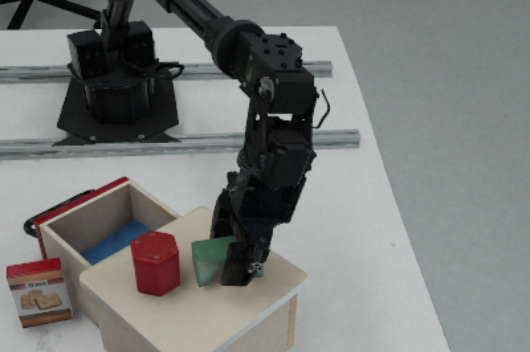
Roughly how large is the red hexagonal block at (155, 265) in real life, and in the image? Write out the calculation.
Real size ≈ 5.8 cm
Endpoints: (151, 230), (160, 296)
Size in the image = √((160 − 151)² + (296 − 230)²) = 67 px
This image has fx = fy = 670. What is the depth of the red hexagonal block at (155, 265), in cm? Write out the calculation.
Distance from the camera = focal length × real size / size in the image = 670 × 5.8 / 67 = 58.0 cm
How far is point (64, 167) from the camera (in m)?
0.89
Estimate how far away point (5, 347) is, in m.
0.67
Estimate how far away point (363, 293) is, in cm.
74.7
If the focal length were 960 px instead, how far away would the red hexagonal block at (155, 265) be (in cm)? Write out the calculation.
Distance from the camera = focal length × real size / size in the image = 960 × 5.8 / 67 = 83.1 cm
